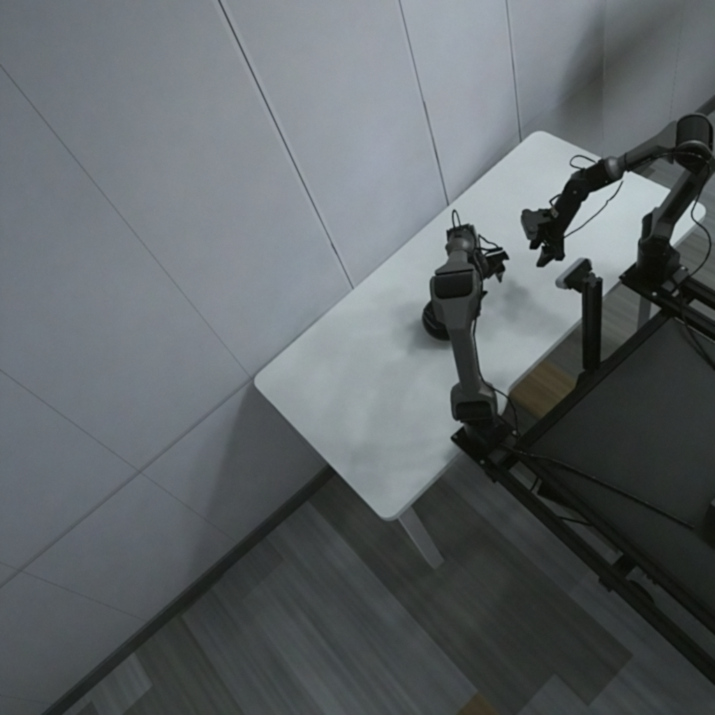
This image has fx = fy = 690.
range offset pixel (x=574, y=143) behind pixel (x=357, y=286) (m)	0.5
pixel (x=135, y=635) depth (from camera) (m)	2.4
pixel (x=190, y=142) camera depth (m)	1.4
point-to-point distance pixel (x=573, y=600)–pixel (x=413, y=79) (m)	1.6
